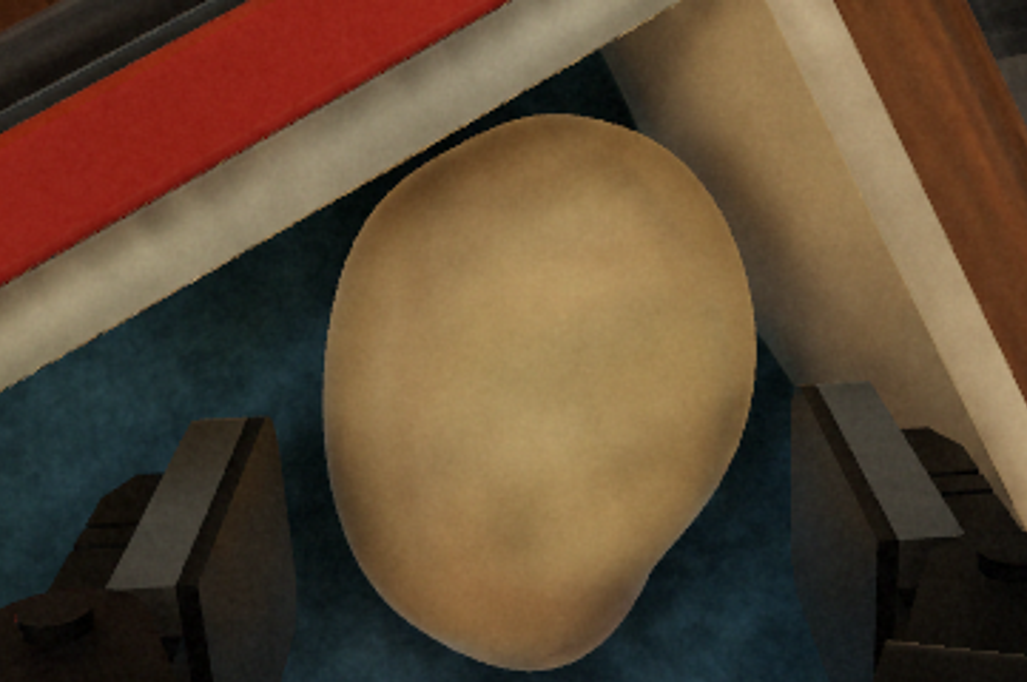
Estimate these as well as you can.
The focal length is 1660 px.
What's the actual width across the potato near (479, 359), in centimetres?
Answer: 4 centimetres.
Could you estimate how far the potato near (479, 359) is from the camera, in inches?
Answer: 6 inches.
